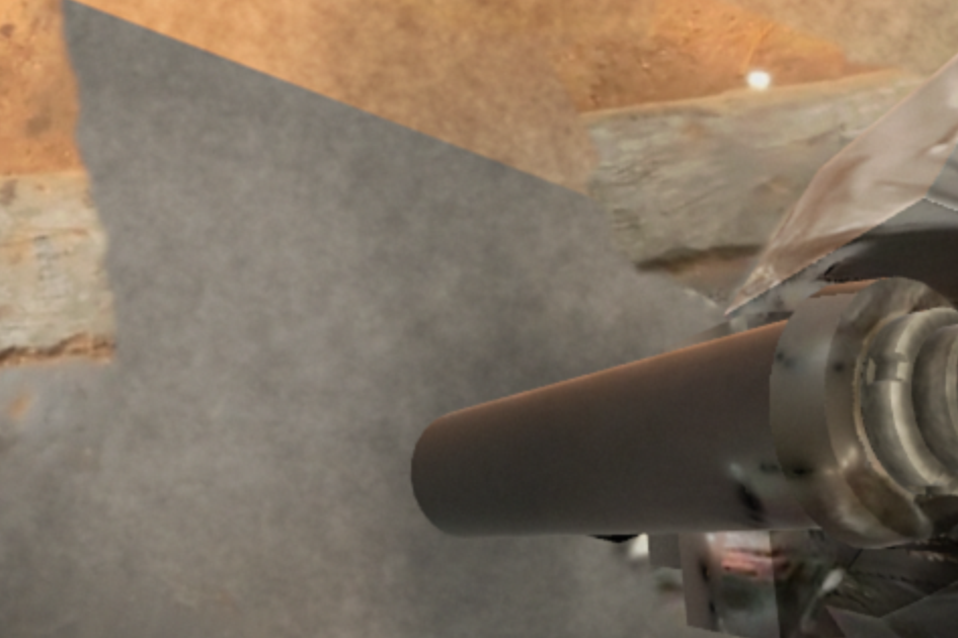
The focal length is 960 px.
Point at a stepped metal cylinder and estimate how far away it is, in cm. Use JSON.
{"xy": [922, 363], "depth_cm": 19.9}
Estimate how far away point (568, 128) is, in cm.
117.6
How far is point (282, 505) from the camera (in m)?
1.139
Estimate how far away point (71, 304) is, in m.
1.143
